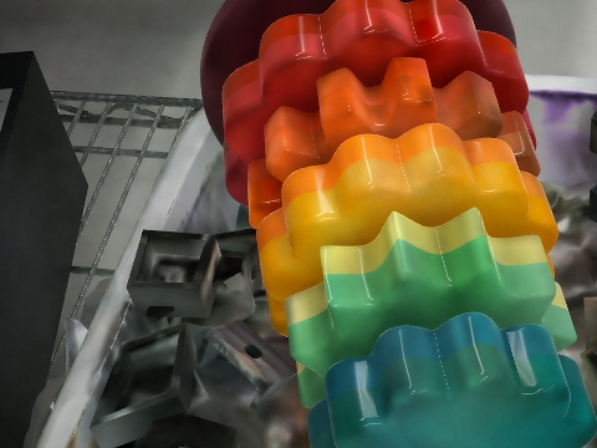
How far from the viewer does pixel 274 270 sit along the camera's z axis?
1.515ft

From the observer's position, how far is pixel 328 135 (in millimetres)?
469

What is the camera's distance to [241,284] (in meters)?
0.564

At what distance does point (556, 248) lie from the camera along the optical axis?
1.953 ft

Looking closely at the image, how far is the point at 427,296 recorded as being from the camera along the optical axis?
41.7 cm

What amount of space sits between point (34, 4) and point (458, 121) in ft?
2.526

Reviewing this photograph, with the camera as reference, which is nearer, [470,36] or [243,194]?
[470,36]

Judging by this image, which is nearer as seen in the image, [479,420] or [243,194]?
[479,420]

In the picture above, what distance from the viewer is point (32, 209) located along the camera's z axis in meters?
0.692

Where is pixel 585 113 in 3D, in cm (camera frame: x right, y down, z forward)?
(14.5, -5.6, 59.5)

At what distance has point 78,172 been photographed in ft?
2.560

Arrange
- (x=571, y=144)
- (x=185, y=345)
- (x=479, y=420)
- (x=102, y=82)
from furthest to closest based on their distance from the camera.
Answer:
1. (x=102, y=82)
2. (x=571, y=144)
3. (x=185, y=345)
4. (x=479, y=420)

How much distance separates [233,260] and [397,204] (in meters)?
0.134

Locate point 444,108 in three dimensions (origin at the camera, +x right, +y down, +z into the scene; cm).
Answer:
(6.0, -4.7, 48.2)

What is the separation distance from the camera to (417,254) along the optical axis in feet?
1.373

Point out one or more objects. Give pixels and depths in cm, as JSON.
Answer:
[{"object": "dark grey bracket", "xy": [168, 357], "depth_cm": 53.0}]

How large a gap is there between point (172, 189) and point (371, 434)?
0.767 ft

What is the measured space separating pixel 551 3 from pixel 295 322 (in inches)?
26.92
